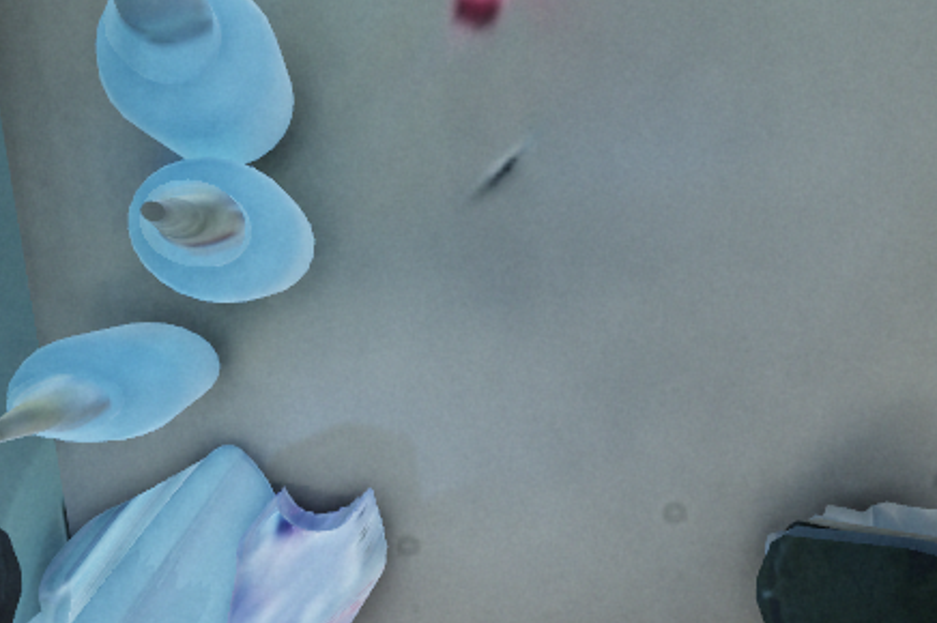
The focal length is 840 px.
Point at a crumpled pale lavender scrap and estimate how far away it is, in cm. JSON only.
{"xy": [276, 570], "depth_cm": 23.2}
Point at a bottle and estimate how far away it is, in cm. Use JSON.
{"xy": [181, 230], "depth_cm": 14.5}
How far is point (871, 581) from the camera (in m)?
0.076
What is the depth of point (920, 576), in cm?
6.9
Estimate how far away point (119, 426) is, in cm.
18.2
